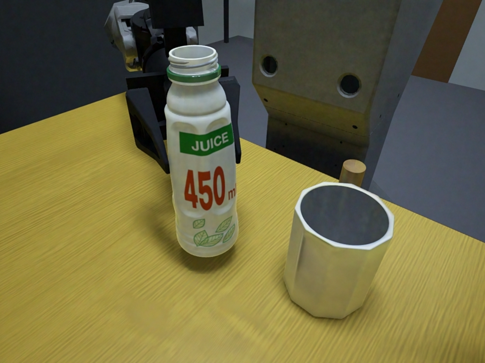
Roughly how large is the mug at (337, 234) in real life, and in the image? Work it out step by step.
Actual size ≈ 13.9 cm
Edges: (304, 309), (361, 183)
Apparent size = √((361 - 304)² + (309 - 183)²) = 138 px
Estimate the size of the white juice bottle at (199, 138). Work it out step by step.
Actual size ≈ 19.6 cm
Edges: (192, 45), (210, 257)
Apparent size = √((210 - 192)² + (257 - 45)²) = 213 px
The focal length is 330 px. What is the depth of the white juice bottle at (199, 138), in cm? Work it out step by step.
Distance = focal length · actual size / apparent size = 330 · 19.6 / 213 = 30.4 cm
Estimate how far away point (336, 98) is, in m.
0.437
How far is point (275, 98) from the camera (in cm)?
50.9
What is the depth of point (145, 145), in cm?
32.0
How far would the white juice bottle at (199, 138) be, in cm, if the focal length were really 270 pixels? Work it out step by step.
Distance = focal length · actual size / apparent size = 270 · 19.6 / 213 = 24.8 cm
